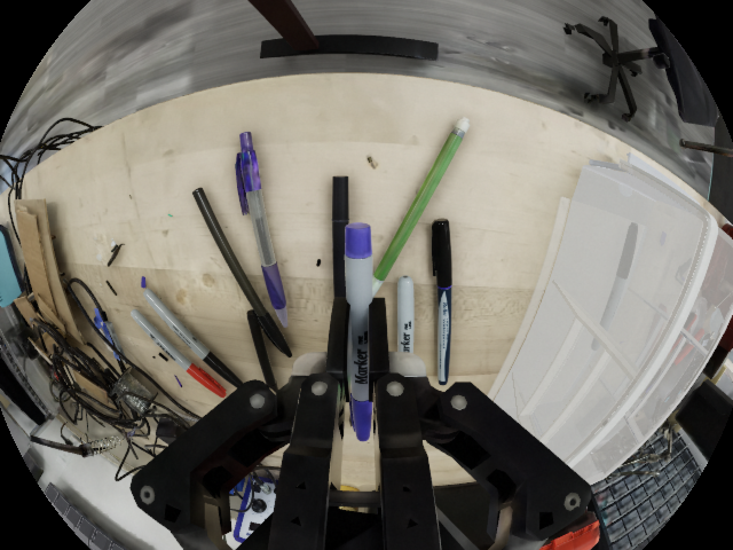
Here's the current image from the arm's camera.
Operator: How far is the light grey marker at (158, 305) from me, looking through this camera? [m]
Robot: 0.192
Operator: Need depth of point (542, 60) from the camera. [m]
Robot: 0.736
Operator: need distance point (586, 65) to the black pen at (259, 306)
[m]
Robot: 1.637
Operator: What is the distance between the camera and the white storage container at (578, 393)? [m]
Robot: 0.113
Operator: From the camera's point of view, which is nearer: the purple writing instrument at (246, 194) or point (425, 336)?
Robot: purple writing instrument at (246, 194)
Operator: Work out how far the light grey marker at (158, 305) is from the white storage container at (578, 393). [m]
Robot: 0.327
Operator: point (435, 127) or the black pen at (259, 306) nearer to camera
Robot: point (435, 127)
